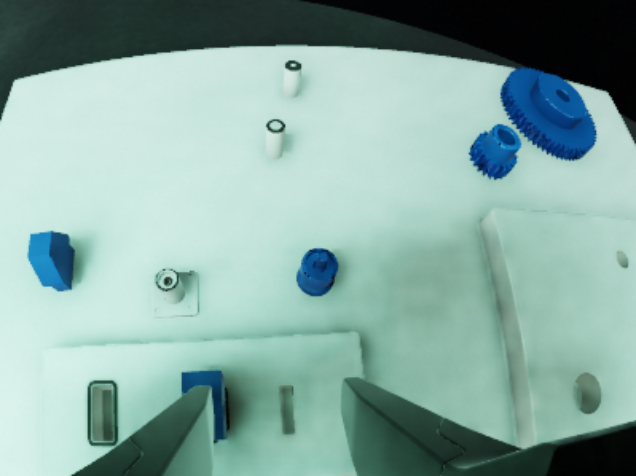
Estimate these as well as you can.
From where the picture was taken, the large blue gear located at column 558, row 136 is about 21.6 centimetres away.
The depth gap between the small blue block located at column 51, row 249 and the farther spot at pixel column 282, row 245 is 3.8 centimetres.
Between the small blue gear located at column 504, row 147 and the small blue stepped cylinder located at column 319, row 277, the distance is 10.8 centimetres.
The z-distance from the camera to the small blue stepped cylinder located at column 319, row 277 is 15.6 centimetres.
The small blue gear located at column 504, row 147 lies at roughly 19.0 centimetres from the camera.
